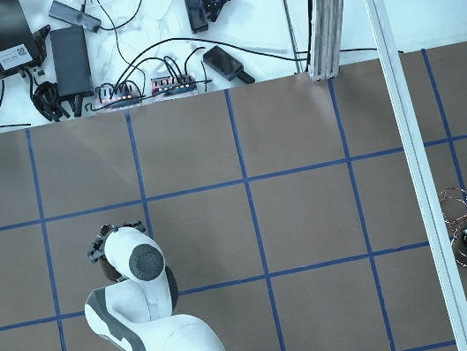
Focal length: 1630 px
Input: Quick check: width of the power brick? Give it in feet.
Output: 0.3 feet
Input: how far apart the adapter at pixel (229,63) and the power brick at pixel (79,73)
Give it in feet.
Output: 1.2 feet
Input: The grey hub at pixel (67,11) — depth? Give it in feet.
Output: 13.4 feet
